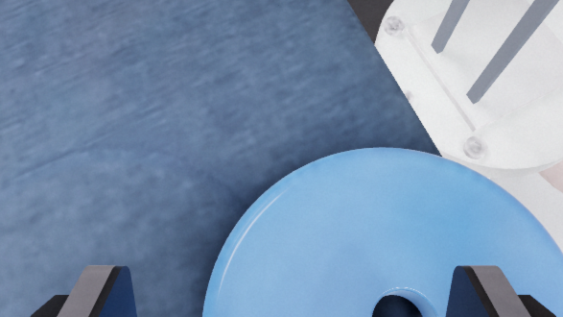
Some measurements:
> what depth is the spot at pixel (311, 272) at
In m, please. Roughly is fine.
0.14 metres.
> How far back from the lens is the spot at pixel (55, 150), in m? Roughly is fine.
0.17 metres.
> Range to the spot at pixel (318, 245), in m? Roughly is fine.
0.14 metres.
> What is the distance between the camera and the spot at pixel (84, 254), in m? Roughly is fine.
0.16 metres.
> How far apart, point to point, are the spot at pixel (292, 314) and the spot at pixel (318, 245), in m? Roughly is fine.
0.02 metres.
